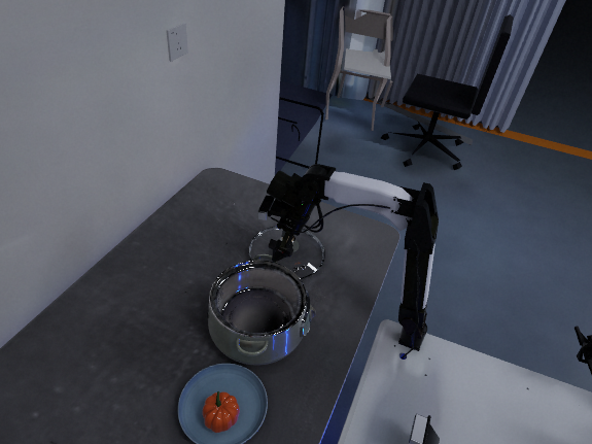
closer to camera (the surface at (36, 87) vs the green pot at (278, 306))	The surface at (36, 87)
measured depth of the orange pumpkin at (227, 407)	928 millimeters
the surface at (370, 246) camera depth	1427 millimeters
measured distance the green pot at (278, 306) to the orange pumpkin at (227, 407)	301 millimeters
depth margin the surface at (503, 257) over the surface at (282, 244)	1524 millimeters
